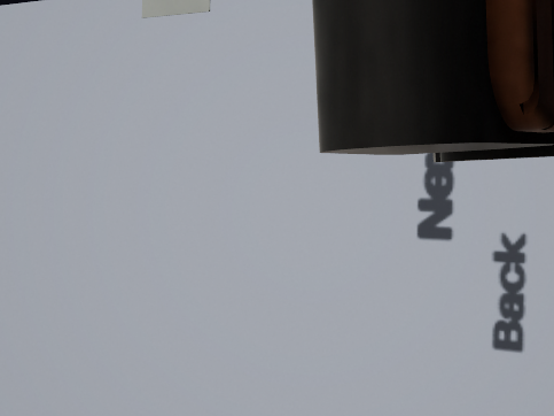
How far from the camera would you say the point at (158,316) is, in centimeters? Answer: 16.5 centimeters.
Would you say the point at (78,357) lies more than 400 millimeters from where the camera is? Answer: No.
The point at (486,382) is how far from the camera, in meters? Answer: 0.131 meters.
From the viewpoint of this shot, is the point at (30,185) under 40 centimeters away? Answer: Yes.
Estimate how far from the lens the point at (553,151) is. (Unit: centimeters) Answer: 6.3 centimeters.
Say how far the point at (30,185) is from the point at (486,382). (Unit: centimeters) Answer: 12.0 centimeters.
